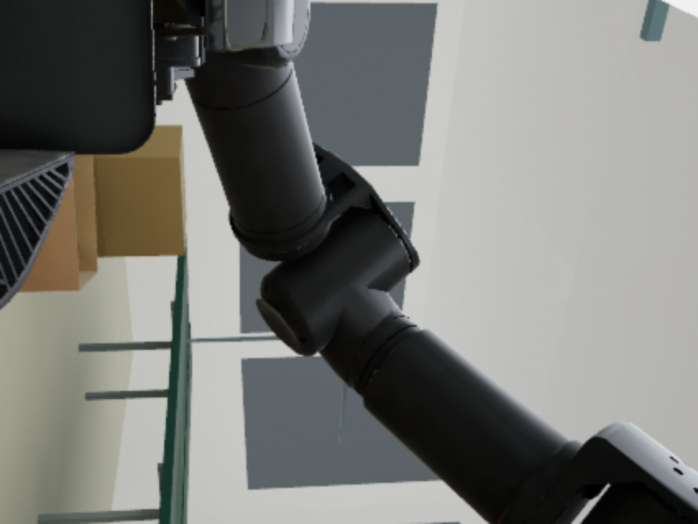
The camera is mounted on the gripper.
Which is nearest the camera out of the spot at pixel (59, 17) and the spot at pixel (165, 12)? The spot at pixel (59, 17).
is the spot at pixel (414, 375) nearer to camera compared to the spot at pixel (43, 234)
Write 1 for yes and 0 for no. 0
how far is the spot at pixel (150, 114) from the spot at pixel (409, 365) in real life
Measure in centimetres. 44.8 cm.
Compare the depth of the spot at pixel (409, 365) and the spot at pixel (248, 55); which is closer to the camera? The spot at pixel (248, 55).
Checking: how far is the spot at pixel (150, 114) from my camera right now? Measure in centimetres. 18.8 cm.
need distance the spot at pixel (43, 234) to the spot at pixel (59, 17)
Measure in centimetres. 5.2 cm.
